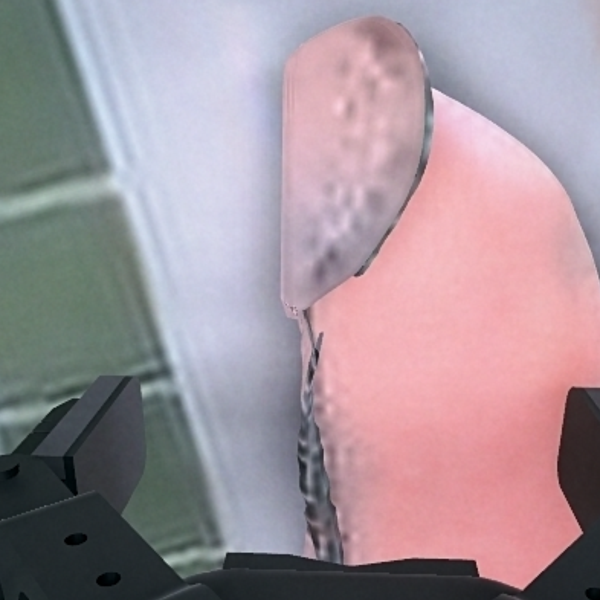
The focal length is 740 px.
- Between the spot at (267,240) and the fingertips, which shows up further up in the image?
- The spot at (267,240) is further up in the image.
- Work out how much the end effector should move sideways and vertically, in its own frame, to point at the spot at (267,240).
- Go 1.9 centimetres to the left and 3.3 centimetres up.
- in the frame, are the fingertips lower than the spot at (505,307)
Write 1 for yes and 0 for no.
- 1.
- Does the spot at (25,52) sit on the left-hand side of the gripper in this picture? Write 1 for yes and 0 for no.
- 1
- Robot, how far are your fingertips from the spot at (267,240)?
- roughly 4.2 centimetres
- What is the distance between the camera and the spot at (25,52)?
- Looks like 14.8 centimetres.
